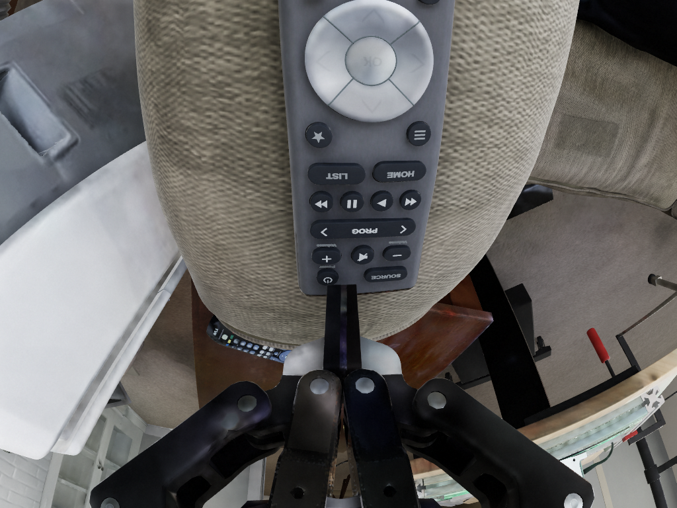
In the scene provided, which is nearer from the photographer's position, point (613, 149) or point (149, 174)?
point (149, 174)

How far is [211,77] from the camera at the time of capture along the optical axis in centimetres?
10.5

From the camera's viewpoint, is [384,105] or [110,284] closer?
[384,105]

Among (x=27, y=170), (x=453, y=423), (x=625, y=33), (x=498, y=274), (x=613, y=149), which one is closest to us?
(x=453, y=423)

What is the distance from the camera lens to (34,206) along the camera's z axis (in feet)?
0.50

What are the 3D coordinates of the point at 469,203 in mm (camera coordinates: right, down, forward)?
(63, -24, 149)

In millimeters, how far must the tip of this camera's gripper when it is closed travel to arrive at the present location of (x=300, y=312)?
66

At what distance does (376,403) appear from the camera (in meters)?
0.08

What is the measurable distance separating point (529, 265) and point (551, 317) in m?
0.47

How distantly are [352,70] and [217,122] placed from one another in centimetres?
6.5

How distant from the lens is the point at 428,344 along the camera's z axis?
17.51 inches

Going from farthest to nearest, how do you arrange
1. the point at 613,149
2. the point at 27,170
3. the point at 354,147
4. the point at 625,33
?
the point at 613,149
the point at 625,33
the point at 27,170
the point at 354,147

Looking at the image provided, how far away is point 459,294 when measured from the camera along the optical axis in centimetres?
44.4

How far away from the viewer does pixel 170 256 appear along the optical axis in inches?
10.31

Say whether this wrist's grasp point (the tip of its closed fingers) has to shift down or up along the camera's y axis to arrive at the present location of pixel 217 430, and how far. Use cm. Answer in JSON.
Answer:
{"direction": "down", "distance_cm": 2.5}

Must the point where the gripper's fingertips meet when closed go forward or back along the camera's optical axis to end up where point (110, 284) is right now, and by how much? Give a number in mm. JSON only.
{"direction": "forward", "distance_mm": 64}

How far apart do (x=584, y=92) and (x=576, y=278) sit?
119.0 cm

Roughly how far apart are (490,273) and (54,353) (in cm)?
74.9

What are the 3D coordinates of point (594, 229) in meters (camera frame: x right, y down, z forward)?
(1.005, -0.097, 1.028)

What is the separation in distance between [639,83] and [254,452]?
60.3 centimetres

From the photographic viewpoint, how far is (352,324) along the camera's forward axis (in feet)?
0.34

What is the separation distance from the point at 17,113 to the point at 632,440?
1078mm

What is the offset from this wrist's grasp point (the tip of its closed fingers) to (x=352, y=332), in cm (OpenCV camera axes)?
(0.3, 0.6, -2.6)

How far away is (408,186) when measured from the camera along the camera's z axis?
10.1 cm

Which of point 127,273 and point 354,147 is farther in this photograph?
point 127,273

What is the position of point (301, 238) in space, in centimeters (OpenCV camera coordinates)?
(-1.3, -0.5, 11.6)

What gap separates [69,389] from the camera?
0.442 ft
